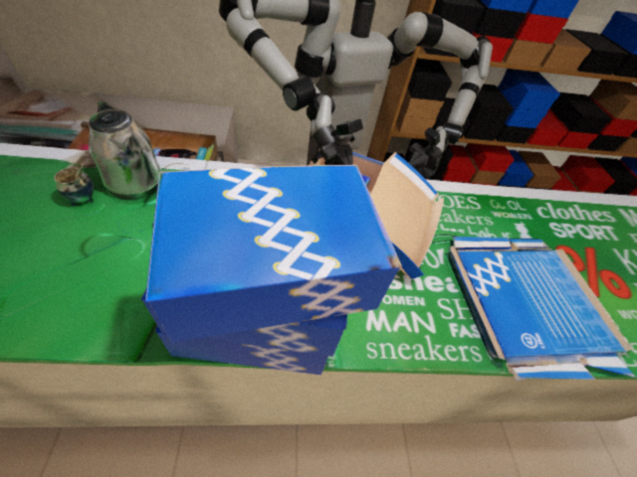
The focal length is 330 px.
To pick up the shoe box at (226, 247), how wide is it across?
(a) 32 cm
(b) 16 cm
(c) 23 cm
(d) 45 cm
(a) 32 cm

Distance of the mate cup from the lens?
(a) 85 cm
(b) 397 cm
(c) 40 cm
(d) 184 cm
(a) 85 cm

Which one is less deep in the scene, the steel electric kettle or the shoe box at (226, 247)?
(a) the shoe box
(b) the steel electric kettle
(a) the shoe box

the depth at the flat blue box at (544, 325)?
(a) 81 cm
(b) 49 cm
(c) 30 cm
(d) 18 cm
(a) 81 cm

